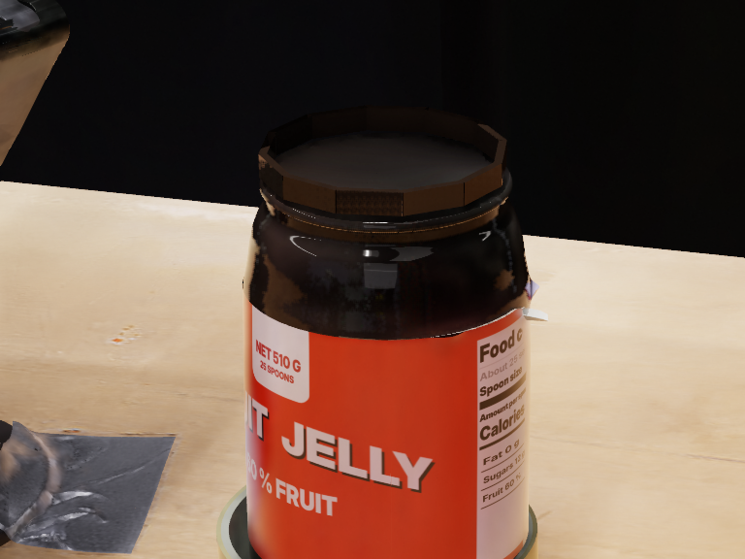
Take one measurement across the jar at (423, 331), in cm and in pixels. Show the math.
True size ~ 7.0 cm
Endpoints: (243, 331), (530, 331)
Size in the image = 530 - 243 = 287 px
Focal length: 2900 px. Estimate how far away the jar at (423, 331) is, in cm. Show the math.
Depth = focal length * true size / size in the image = 2900 * 7.0 / 287 = 70.7 cm
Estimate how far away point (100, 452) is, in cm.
84.0
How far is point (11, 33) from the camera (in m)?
0.71
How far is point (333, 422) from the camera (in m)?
0.69
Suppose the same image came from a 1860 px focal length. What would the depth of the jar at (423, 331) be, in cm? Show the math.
Depth = focal length * true size / size in the image = 1860 * 7.0 / 287 = 45.4 cm
